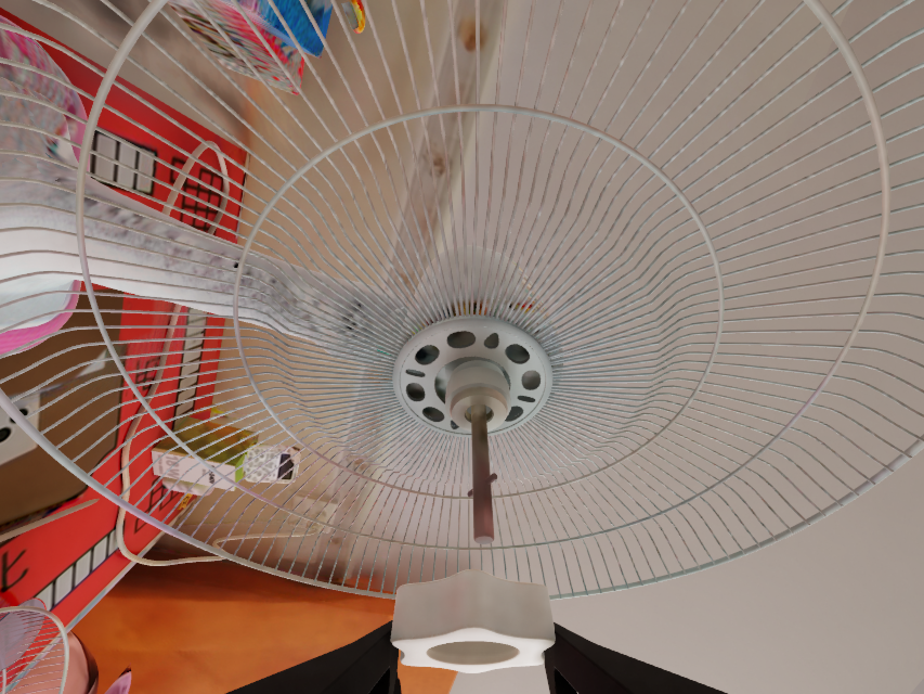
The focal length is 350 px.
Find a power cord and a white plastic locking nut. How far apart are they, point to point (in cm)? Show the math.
Power cord: pixel (137, 558), depth ≈ 52.7 cm
White plastic locking nut: pixel (446, 617), depth ≈ 10.5 cm
Gap across the image ≈ 53.9 cm
Depth gap = 52.7 - 10.5 = 42.2 cm
Total distance = sqrt(gap across the image^2 + depth gap^2) = sqrt(53.9^2 + 42.2^2) = 68.5 cm
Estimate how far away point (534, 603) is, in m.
0.11
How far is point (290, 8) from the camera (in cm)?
39.4
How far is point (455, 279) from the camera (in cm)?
21.4
